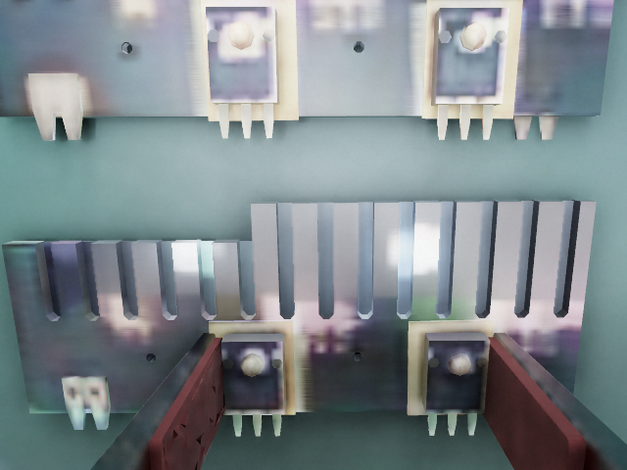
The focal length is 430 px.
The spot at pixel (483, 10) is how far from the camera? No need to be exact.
10 cm.
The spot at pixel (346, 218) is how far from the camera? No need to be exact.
11 cm.
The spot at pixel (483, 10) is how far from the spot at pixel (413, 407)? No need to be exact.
10 cm.
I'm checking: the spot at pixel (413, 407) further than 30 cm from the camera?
No.
